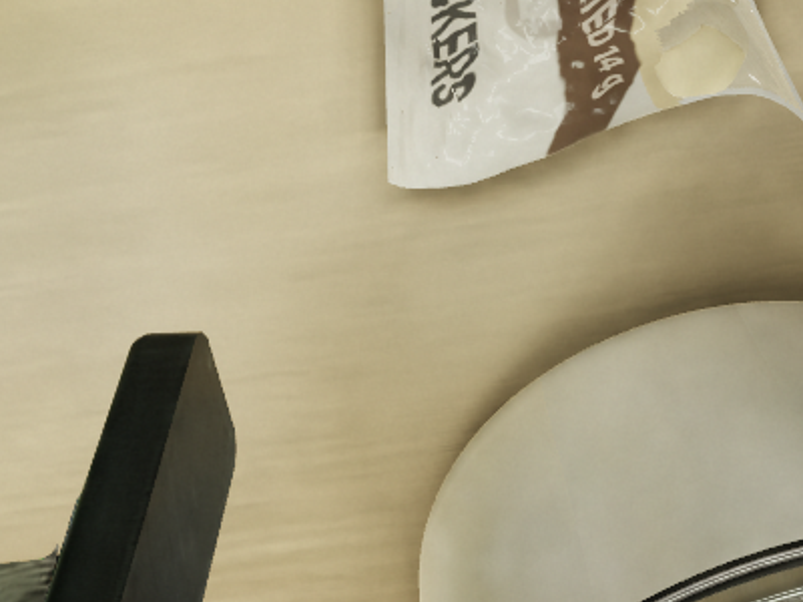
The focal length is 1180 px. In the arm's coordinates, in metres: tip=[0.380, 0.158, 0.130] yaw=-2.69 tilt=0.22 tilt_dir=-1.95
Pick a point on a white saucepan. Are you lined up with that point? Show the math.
White saucepan: at (585, 556)
Spot straight below the gripper: (474, 20)
Error right in the image ≈ 0.014 m
Error up in the image ≈ -0.092 m
Image right, in the arm's axes = (cos(yaw), sin(yaw)) = (cos(-2.69), sin(-2.69)) = (-0.900, -0.436)
Image up, in the arm's axes = (-sin(yaw), cos(yaw)) = (0.436, -0.900)
Move = error right * image right + error up * image up = 0.014 * (-0.900, -0.436) + (-0.092) * (0.436, -0.900) = (-0.053, 0.077) m
Target = tip + move = (0.380, 0.158) + (-0.053, 0.077) = (0.327, 0.235) m
Length of the move = sqrt((-0.053)^2 + 0.077^2) = 0.093 m
Lined up (within 0.02 m)? 0.093 >= 0.02, so no
